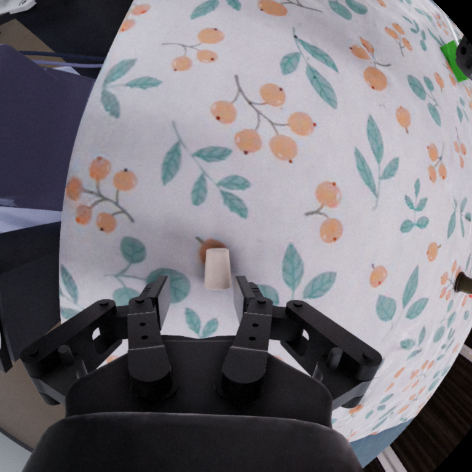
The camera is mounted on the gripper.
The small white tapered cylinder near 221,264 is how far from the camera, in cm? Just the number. 15.3
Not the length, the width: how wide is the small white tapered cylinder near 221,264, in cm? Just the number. 1.8
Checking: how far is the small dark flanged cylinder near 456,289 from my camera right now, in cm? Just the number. 17.3
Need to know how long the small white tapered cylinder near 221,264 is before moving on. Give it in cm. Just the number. 2.9
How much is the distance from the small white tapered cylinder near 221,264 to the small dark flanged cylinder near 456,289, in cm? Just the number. 35.8
